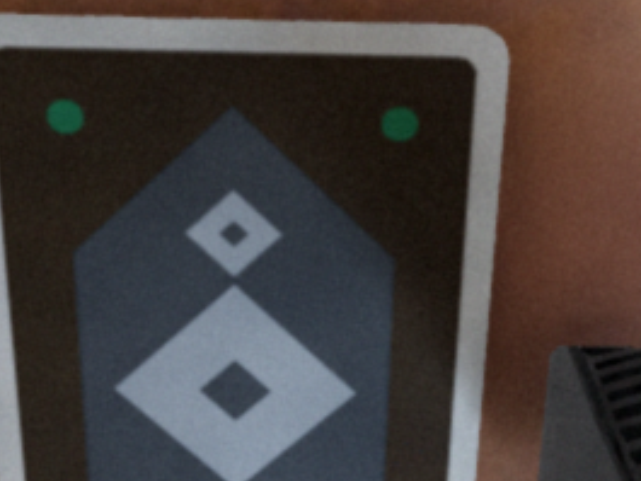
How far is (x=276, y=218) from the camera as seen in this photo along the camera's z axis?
0.14 m

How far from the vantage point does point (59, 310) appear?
147mm

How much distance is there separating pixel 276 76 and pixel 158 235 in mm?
21

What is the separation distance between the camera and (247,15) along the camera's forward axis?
13.4 centimetres

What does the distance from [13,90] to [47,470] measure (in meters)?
0.04

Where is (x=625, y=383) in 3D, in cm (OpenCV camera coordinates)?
(2.7, 1.3, 12.5)

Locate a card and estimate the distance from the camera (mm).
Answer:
[139,189], 140 mm

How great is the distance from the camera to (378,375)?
0.15 meters

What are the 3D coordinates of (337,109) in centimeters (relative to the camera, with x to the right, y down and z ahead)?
(0.2, -1.3, 13.6)

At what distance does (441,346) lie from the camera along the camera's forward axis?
0.486 ft

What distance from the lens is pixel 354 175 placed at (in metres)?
0.14

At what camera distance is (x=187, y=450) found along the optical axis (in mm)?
155

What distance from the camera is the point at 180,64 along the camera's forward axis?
134 millimetres

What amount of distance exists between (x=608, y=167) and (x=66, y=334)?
5.9cm
